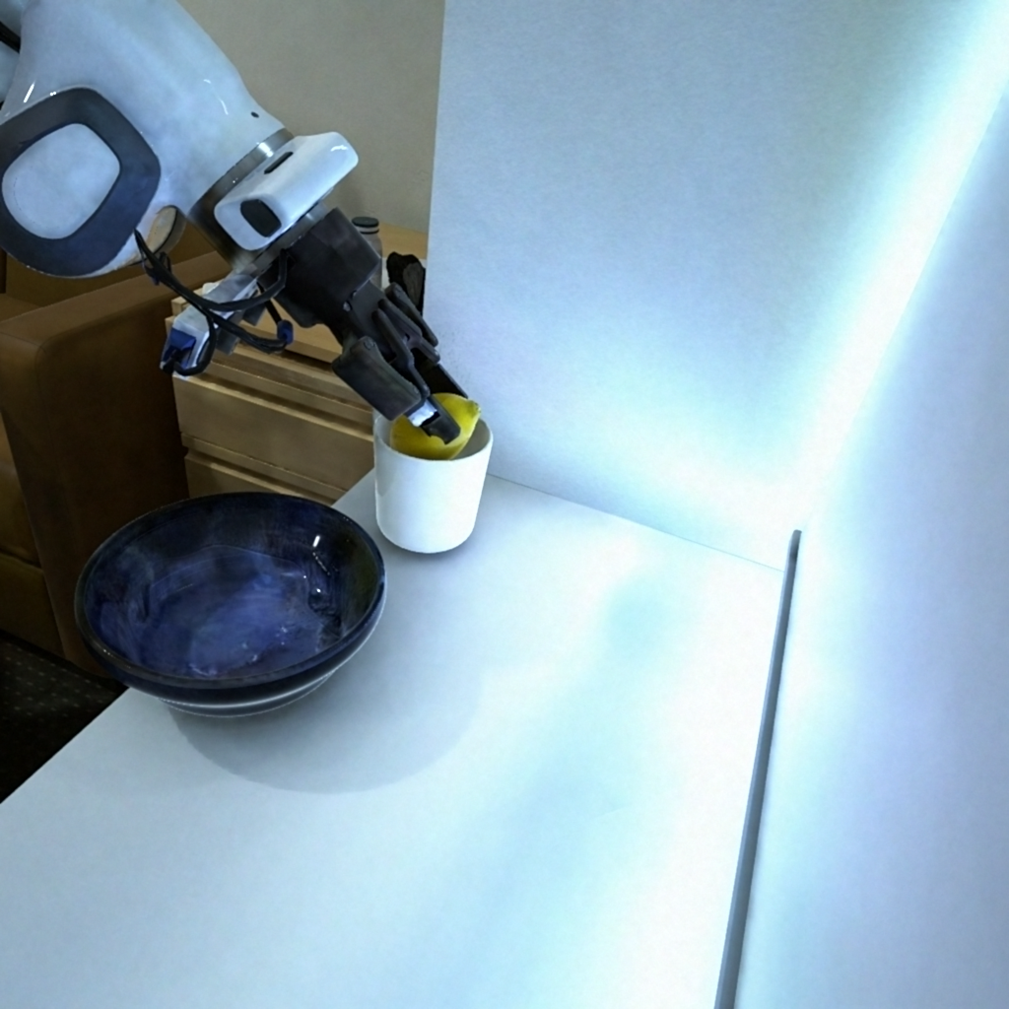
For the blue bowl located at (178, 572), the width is 18 centimetres.
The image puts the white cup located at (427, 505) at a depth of 59 centimetres.
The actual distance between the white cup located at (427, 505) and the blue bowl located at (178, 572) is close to 18 centimetres.
